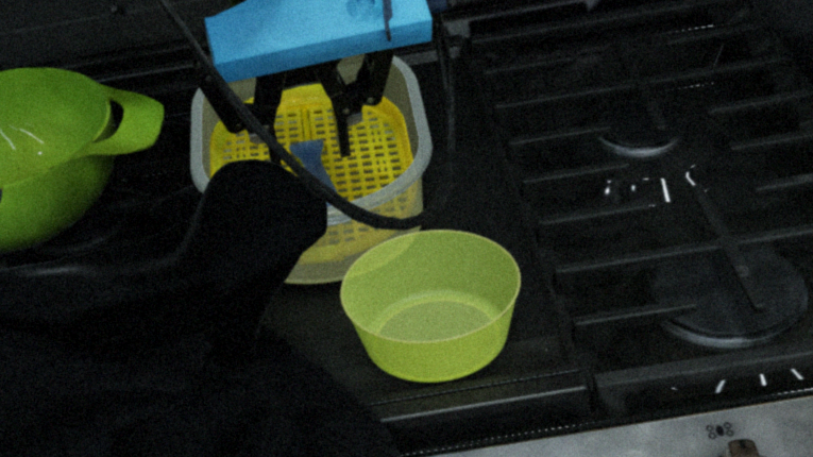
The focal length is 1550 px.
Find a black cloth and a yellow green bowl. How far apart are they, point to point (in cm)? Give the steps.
Black cloth: at (166, 343), depth ≈ 101.4 cm
Yellow green bowl: at (444, 310), depth ≈ 106.3 cm
Offset in the image plane ≈ 18.8 cm
Depth offset = 106.3 - 101.4 = 4.9 cm
Straight-line distance = √(offset in the image plane² + depth offset²) = √(18.8² + 4.9²) = 19.4 cm
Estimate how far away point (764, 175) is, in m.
1.251
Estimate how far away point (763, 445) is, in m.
0.949
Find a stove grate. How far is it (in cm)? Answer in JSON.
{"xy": [483, 47], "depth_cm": 136.6}
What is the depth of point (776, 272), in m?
1.099
